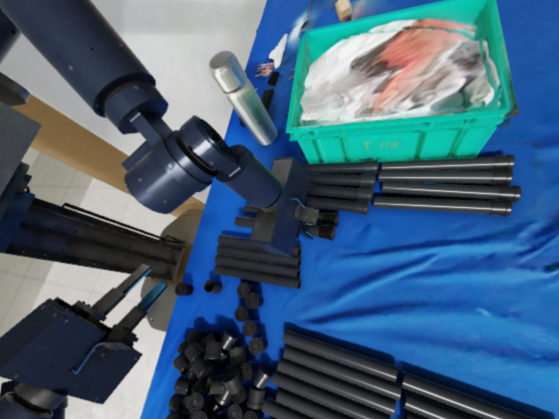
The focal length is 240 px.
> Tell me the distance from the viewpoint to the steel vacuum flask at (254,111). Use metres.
0.627
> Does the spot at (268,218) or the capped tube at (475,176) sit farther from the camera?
capped tube at (475,176)
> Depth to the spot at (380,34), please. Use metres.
0.570
